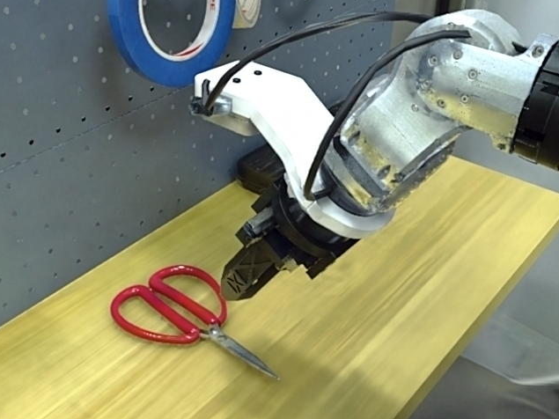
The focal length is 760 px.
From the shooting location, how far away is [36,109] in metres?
0.565

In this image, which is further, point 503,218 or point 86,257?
point 503,218

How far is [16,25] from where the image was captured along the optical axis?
0.527 m

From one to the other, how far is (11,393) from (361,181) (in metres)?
0.309

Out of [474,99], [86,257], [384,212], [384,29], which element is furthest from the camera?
[384,29]

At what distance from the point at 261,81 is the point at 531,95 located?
17.2 cm

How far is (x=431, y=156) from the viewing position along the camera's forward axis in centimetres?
39.0

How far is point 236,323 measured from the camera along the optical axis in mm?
619

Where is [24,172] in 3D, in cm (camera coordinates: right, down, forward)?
(-19.2, -2.7, 57.5)

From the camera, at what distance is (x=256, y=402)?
1.798ft

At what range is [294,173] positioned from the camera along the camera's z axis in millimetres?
428

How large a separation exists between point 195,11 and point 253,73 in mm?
222

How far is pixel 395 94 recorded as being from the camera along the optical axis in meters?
0.382

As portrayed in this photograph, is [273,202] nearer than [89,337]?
Yes

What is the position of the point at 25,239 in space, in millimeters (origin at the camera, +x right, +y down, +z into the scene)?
(-200, 24, 599)

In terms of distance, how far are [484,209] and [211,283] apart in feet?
0.987

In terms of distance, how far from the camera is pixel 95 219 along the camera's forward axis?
65.5 centimetres
